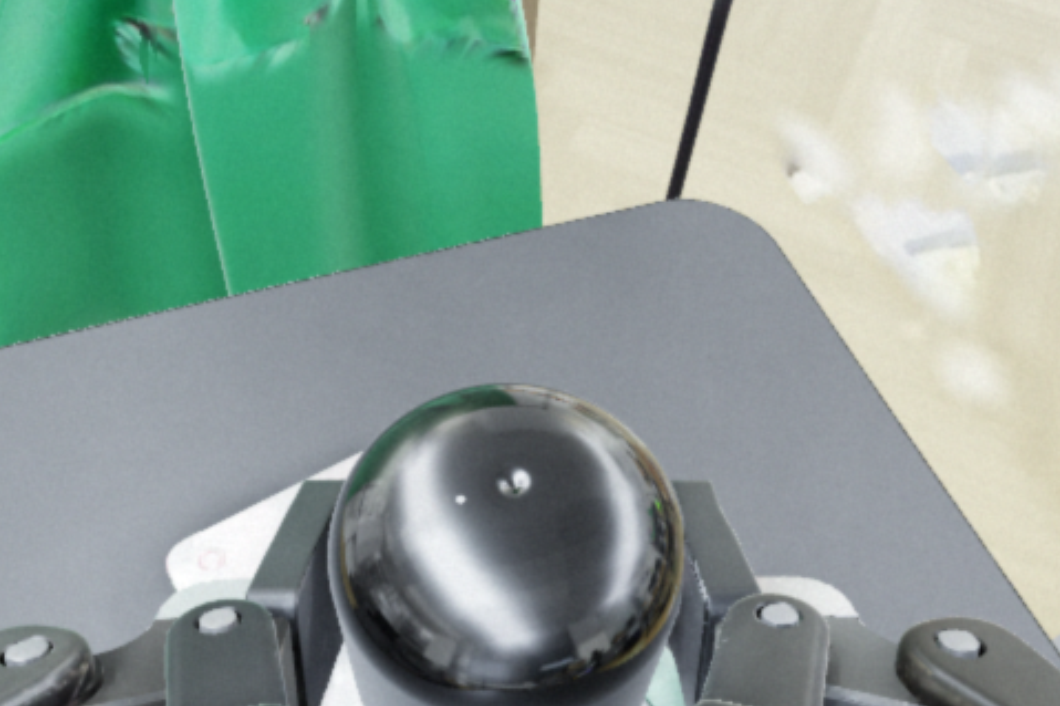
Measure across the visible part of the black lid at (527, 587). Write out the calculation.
True size ≈ 4.7 cm
Edges: (329, 587), (681, 587)
Apparent size = 681 − 329 = 352 px
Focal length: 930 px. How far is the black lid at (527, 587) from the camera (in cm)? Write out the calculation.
Distance = focal length × true size ÷ apparent size = 930 × 4.7 ÷ 352 = 12.4 cm
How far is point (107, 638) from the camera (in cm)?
35.8
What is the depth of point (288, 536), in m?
0.129
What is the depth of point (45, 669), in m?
0.098
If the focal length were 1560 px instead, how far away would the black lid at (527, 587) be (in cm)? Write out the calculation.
Distance = focal length × true size ÷ apparent size = 1560 × 4.7 ÷ 352 = 20.8 cm
